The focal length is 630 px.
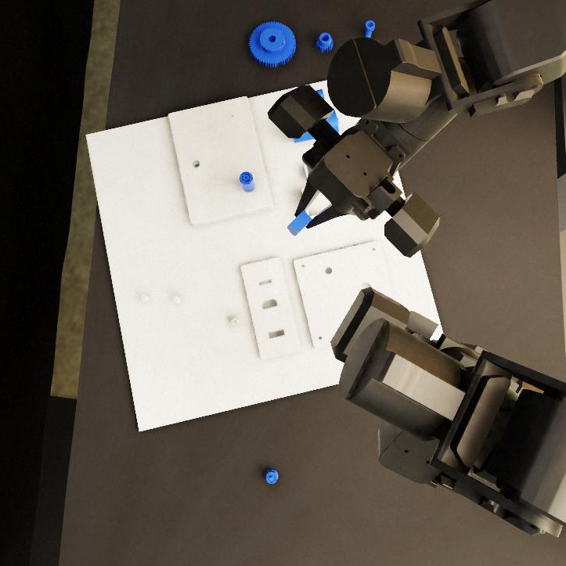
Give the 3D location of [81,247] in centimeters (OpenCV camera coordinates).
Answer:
(-53.4, -9.4, 166.3)

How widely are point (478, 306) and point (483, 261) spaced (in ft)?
0.186

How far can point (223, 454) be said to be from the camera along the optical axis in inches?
30.19

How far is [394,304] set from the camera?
1.632 feet

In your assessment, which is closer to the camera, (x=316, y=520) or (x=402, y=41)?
(x=402, y=41)

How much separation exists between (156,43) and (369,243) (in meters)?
0.397

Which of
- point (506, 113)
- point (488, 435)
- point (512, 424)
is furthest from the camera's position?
point (506, 113)

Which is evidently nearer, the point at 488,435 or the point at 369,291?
the point at 488,435

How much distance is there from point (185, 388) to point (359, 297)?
34.0 cm

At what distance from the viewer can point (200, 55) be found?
830 mm

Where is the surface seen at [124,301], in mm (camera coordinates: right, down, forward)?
(-197, 23, 785)

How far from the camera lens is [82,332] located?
1635 millimetres

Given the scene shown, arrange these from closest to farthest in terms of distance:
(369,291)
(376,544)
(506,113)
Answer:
(369,291)
(376,544)
(506,113)

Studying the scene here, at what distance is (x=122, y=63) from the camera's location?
832mm

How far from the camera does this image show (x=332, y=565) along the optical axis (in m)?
0.749

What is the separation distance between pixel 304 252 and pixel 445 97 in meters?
0.355

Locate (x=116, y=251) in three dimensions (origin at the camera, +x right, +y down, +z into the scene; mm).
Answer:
(-210, -40, 793)

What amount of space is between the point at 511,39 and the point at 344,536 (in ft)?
1.870

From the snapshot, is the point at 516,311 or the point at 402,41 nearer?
the point at 402,41

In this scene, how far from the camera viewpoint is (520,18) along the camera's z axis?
1.449 feet

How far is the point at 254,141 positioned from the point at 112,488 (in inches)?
17.92

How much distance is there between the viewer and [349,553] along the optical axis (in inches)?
29.52

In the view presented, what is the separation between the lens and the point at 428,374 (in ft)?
1.235
